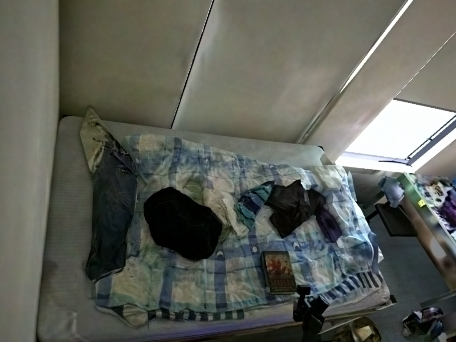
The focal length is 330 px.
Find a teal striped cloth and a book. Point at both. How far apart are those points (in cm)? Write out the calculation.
Teal striped cloth: pixel (252, 197), depth ≈ 214.4 cm
Book: pixel (276, 282), depth ≈ 179.5 cm
Gap across the image ≈ 44.9 cm
Depth gap = 214.4 - 179.5 = 34.9 cm
Distance = sqrt(gap across the image^2 + depth gap^2) = sqrt(44.9^2 + 34.9^2) = 56.9 cm
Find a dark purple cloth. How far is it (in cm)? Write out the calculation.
Position in the image: (325, 220)
Edge pixels: (319, 208), (337, 240)
Size in the image = sqrt((337 - 319)^2 + (240 - 208)^2) = 37 px
True size ≈ 25.8 cm
Distance = focal length * true size / size in the image = 330 * 25.8 / 37 = 230.1 cm
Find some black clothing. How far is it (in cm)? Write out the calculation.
Position in the image: (185, 221)
Edge pixels: (143, 204), (217, 243)
Size in the image = sqrt((217 - 143)^2 + (243 - 204)^2) = 84 px
True size ≈ 48.4 cm
Distance = focal length * true size / size in the image = 330 * 48.4 / 84 = 190.1 cm
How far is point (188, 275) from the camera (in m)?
1.719
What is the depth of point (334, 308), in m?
1.987
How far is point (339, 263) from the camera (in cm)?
210.8
